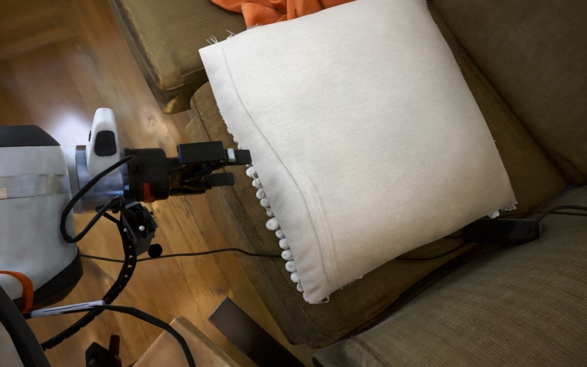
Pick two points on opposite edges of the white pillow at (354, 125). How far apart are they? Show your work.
True size: about 41.6 cm
Edge pixels: (303, 16), (412, 249)
Apparent size = sqrt((412 - 303)^2 + (249 - 16)^2) = 257 px
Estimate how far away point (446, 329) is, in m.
0.425
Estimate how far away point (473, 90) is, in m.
0.730
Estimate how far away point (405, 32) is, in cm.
55.1
